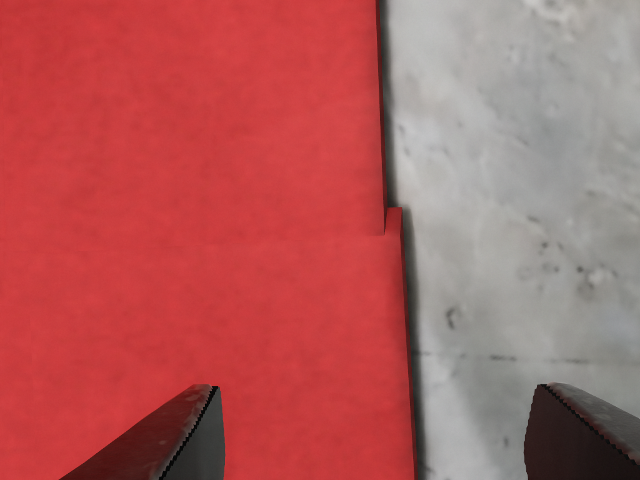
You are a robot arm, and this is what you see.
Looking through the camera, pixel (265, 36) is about 15 cm away.
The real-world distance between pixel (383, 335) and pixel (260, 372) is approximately 3 cm.
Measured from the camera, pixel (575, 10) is 16 cm away.
